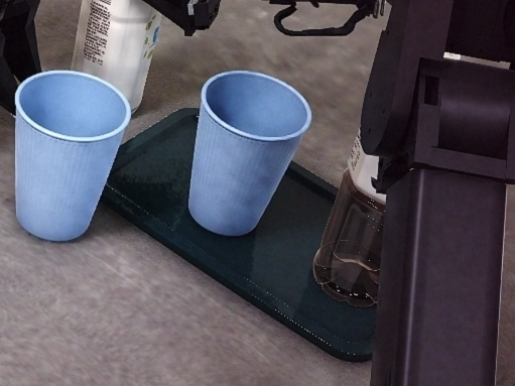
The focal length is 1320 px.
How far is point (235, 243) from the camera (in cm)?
101.0
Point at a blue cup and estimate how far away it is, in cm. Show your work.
Position in the image: (51, 179)
Endpoints: (73, 70), (73, 238)
Apparent size = 238 - 70 = 168 px
Physical size ~ 12.4 cm
Depth = focal length * physical size / apparent size = 1320 * 12.4 / 168 = 97.4 cm
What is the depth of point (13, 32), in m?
1.029
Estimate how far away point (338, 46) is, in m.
1.265
